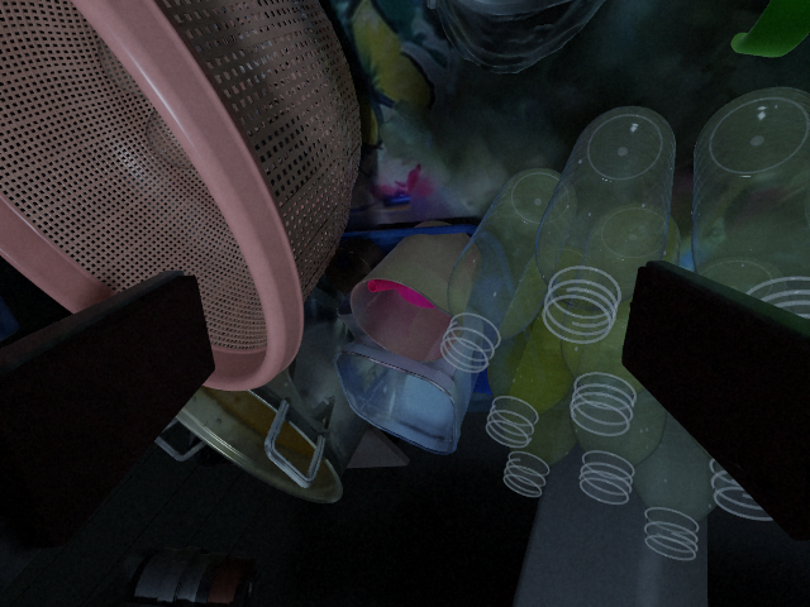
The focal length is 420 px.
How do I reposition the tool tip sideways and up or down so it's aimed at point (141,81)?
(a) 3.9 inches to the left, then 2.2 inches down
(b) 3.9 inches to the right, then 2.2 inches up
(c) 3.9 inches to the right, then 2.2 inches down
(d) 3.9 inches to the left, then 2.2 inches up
(d) 3.9 inches to the left, then 2.2 inches up

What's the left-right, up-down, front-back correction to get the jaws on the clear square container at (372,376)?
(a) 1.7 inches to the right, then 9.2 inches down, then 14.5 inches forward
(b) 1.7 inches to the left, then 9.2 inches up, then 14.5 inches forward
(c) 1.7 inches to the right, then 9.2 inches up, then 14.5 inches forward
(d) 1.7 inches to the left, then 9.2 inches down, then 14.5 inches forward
(d) 1.7 inches to the left, then 9.2 inches down, then 14.5 inches forward

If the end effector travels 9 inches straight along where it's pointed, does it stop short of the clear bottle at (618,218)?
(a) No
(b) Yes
(a) No

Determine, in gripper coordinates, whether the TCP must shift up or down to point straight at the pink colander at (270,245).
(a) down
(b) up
(a) down

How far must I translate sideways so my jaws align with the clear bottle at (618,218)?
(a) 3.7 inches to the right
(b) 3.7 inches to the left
(a) 3.7 inches to the right

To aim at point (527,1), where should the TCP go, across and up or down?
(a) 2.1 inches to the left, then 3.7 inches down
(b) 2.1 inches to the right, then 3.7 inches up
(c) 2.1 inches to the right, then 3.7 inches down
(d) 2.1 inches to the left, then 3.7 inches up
(b) 2.1 inches to the right, then 3.7 inches up

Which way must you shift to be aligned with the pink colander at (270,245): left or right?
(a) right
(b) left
(b) left

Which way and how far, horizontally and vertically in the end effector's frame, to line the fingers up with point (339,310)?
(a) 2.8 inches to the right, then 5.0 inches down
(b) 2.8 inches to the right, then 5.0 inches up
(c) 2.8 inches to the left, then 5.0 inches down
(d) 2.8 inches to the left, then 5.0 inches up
(c) 2.8 inches to the left, then 5.0 inches down

